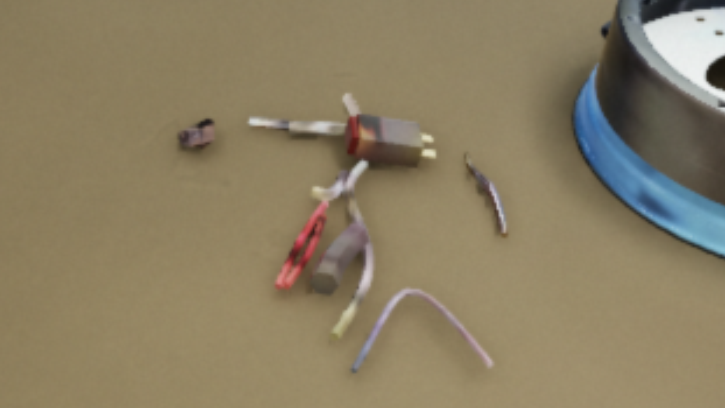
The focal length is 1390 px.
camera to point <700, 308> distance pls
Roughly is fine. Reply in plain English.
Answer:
Depth: 65 centimetres.
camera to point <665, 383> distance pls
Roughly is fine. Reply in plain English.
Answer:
Depth: 60 centimetres.
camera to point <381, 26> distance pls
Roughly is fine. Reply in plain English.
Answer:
Depth: 84 centimetres.
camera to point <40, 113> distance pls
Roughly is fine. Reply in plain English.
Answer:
Depth: 74 centimetres.
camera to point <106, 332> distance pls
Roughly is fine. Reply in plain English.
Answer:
Depth: 61 centimetres.
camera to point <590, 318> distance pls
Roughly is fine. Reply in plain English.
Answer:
Depth: 64 centimetres.
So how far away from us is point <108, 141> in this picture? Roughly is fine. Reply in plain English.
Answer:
Its depth is about 72 centimetres.
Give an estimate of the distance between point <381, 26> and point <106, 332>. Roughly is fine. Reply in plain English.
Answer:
Looks like 31 centimetres.
